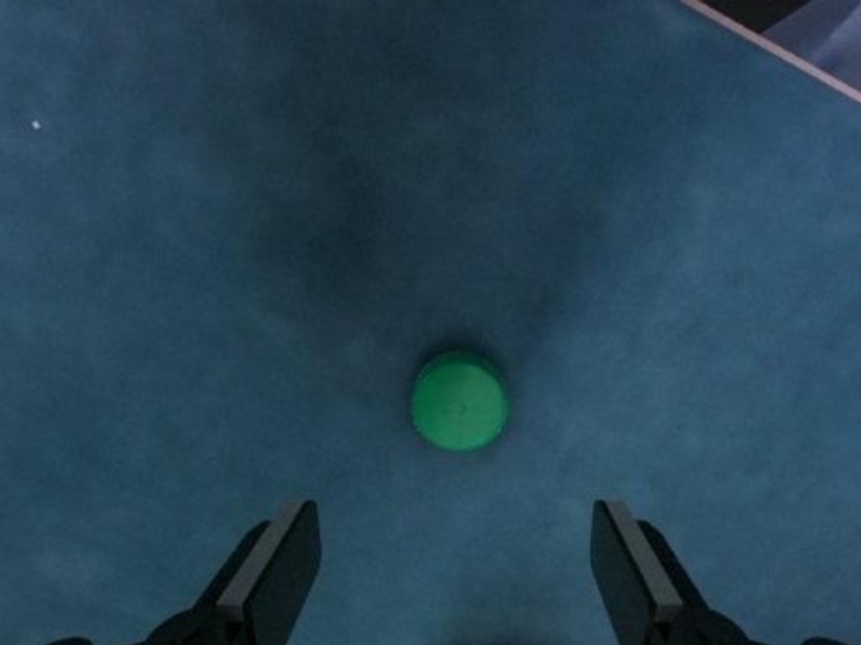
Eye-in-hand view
To fit around the green cap, the fingers should spread 0.041 m.
Seen from the camera, the green cap lies at a depth of 0.192 m.
